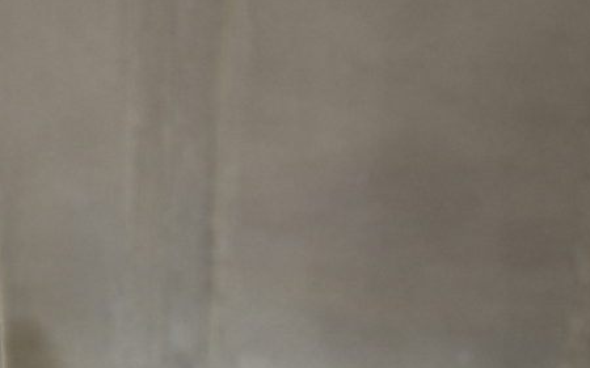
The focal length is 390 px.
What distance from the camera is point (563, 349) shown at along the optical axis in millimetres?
47

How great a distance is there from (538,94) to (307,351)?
0.047m

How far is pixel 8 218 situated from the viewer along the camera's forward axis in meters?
0.074

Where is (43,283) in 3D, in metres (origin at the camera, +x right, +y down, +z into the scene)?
(-0.041, 0.016, 0.075)

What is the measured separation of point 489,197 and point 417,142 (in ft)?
0.036

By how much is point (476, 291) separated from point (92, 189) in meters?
0.059

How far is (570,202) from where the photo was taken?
0.141 feet

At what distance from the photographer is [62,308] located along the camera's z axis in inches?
2.95

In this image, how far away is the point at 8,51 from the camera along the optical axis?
0.067 metres

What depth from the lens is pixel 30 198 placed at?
0.236ft

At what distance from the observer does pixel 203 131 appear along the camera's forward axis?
0.062 m

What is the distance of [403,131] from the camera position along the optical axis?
4.8 centimetres

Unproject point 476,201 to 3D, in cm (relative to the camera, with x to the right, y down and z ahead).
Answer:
(2.3, 0.2, 4.7)

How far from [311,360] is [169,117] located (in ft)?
0.138

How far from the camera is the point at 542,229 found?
0.045 m

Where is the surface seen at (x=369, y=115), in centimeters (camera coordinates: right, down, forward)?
(1.0, -0.9, 4.9)
